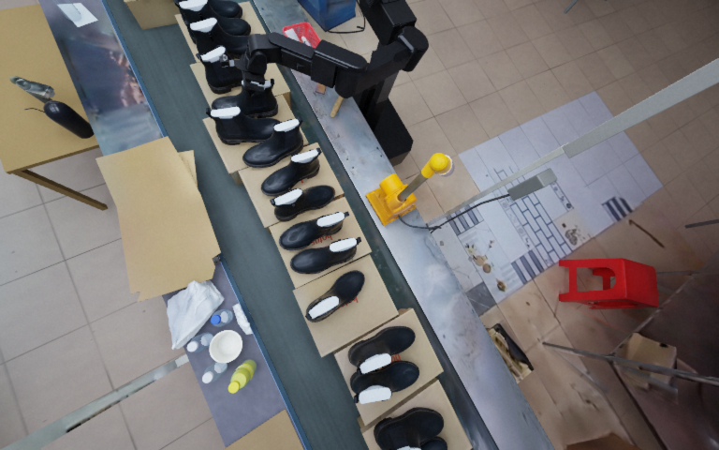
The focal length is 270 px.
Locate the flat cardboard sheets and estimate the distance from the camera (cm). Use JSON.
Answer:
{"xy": [163, 241], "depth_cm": 98.0}

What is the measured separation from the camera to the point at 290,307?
1.091 meters

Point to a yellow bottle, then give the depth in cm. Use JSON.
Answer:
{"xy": [244, 370], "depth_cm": 86.6}

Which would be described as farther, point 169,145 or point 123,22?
point 123,22

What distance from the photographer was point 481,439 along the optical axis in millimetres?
1112

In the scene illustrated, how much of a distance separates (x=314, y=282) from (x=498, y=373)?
917 mm

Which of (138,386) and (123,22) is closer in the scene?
(138,386)

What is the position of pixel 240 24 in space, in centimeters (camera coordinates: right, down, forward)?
(-51.6, -86.5, 116.0)

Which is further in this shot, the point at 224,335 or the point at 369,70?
the point at 224,335

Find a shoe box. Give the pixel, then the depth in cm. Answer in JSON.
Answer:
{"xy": [356, 318], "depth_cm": 100.5}

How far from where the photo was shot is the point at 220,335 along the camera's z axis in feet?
3.201

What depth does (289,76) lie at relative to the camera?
1.350m

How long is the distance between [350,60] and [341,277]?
0.728 meters

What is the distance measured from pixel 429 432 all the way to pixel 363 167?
1077mm

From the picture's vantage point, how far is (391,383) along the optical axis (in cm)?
87.9

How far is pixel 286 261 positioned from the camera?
1.008m

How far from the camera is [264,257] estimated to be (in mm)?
1117

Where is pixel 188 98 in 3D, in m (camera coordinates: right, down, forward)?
(-0.776, -0.572, 1.218)

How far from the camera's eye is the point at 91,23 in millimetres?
1201

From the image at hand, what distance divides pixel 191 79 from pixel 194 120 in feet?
0.712

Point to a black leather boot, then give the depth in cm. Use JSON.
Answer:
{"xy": [232, 126], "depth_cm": 98.1}
